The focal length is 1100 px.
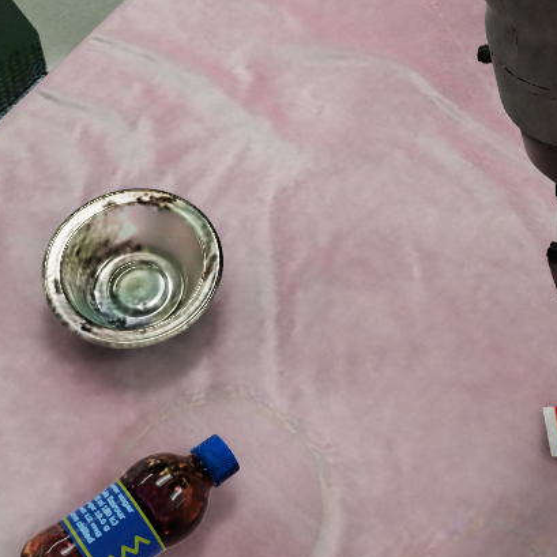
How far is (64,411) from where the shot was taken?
779 millimetres

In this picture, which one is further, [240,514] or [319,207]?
[319,207]

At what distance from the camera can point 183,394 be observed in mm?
783

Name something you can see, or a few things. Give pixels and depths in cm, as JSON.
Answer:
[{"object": "silver metal bowl", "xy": [117, 245], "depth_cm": 83.6}]

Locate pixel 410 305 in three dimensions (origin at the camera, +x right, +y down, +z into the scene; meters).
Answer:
(0.096, 0.019, 0.811)

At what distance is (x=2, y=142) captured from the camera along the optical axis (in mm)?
895

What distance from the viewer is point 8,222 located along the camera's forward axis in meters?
0.857

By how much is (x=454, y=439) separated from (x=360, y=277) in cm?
13.9

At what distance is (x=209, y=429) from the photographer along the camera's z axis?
77.0cm

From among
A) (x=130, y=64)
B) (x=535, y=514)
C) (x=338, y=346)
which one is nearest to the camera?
(x=535, y=514)

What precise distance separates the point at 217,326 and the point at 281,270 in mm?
66

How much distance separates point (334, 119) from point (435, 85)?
0.089 meters

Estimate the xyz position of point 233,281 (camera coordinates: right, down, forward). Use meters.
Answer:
(-0.034, 0.002, 0.825)

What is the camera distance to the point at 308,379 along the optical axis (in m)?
0.786

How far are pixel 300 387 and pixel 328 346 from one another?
0.038 metres

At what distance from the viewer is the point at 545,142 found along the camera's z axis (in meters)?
0.537

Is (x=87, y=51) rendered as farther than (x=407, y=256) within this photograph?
Yes

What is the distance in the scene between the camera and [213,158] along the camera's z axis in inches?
34.61
